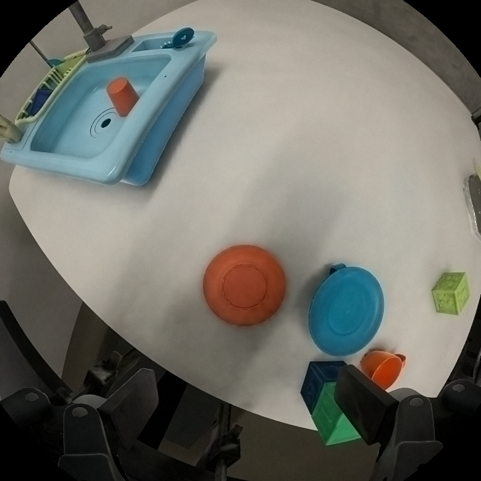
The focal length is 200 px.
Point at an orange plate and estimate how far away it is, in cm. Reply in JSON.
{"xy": [246, 295], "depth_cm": 22.0}
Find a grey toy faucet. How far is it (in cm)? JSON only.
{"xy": [120, 47], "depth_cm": 15.8}
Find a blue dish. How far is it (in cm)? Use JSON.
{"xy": [351, 305], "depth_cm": 18.4}
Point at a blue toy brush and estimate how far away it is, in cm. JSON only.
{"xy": [188, 31], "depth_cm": 13.7}
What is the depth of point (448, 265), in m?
0.233
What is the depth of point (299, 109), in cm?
25.8
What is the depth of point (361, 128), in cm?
25.8
